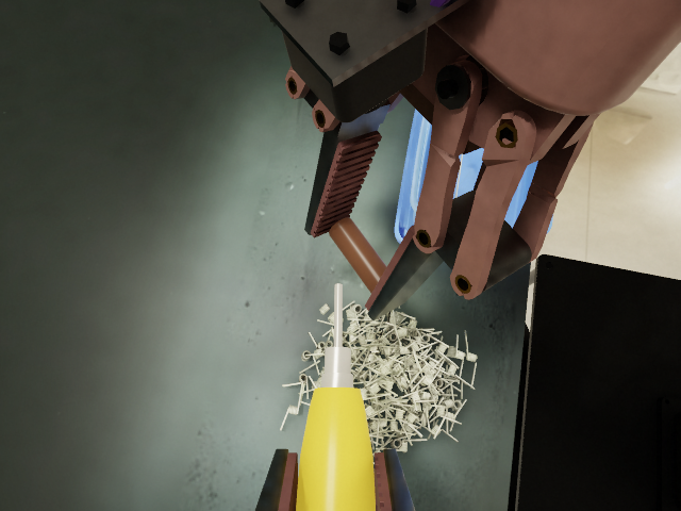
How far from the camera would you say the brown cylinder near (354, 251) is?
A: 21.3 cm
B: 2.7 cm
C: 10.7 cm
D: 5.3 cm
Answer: A
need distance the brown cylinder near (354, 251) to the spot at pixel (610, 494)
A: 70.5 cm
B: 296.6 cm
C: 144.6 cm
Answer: A
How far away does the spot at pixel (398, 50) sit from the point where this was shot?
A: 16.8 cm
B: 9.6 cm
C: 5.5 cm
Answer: B
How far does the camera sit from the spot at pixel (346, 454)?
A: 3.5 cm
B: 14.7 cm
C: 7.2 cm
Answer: B
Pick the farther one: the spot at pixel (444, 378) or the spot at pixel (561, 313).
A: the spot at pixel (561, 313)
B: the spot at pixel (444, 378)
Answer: A
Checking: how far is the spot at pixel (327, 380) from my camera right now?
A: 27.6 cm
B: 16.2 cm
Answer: B
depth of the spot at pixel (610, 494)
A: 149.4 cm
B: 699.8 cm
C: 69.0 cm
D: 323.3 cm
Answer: C
